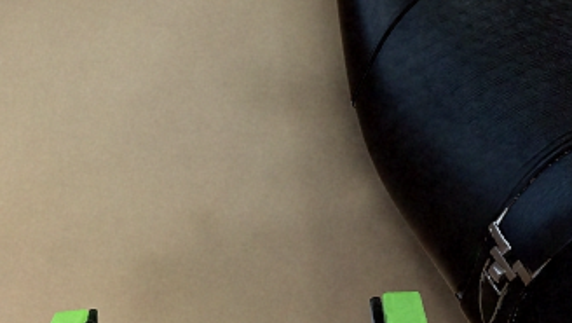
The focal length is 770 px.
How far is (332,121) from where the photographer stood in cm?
30.2

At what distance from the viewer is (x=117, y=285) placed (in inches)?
11.95

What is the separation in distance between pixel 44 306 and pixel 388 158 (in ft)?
0.487

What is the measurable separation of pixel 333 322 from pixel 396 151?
78mm

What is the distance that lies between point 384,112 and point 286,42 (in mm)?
55

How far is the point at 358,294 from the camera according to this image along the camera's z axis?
0.303 meters

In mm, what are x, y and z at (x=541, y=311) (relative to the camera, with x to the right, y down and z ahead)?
(75, 44, 222)

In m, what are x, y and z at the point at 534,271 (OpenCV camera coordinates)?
(0.072, 0.032, 0.220)

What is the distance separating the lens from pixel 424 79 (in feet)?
0.843

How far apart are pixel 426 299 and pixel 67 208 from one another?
0.147m

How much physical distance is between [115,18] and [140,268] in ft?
0.324

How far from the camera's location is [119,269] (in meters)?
0.303

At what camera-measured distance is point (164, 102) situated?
0.994ft

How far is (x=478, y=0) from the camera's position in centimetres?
25.4

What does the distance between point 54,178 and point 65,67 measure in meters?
0.044

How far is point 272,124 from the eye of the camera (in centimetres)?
30.3

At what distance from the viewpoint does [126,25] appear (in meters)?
0.303

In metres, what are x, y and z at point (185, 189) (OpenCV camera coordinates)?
(-0.040, 0.011, 0.303)
